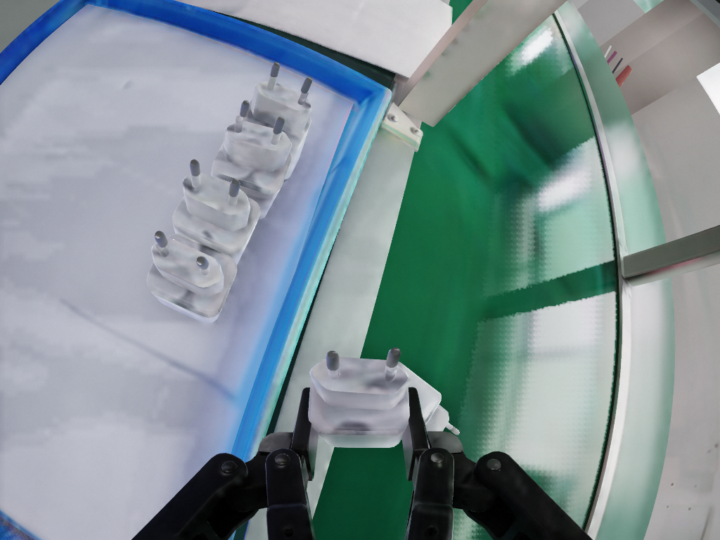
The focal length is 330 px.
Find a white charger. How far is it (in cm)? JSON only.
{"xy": [373, 413], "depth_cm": 11.7}
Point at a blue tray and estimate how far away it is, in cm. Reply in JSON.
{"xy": [270, 387], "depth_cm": 15.8}
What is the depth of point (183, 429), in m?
0.151
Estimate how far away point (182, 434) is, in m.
0.150
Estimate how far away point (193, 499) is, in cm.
7.5
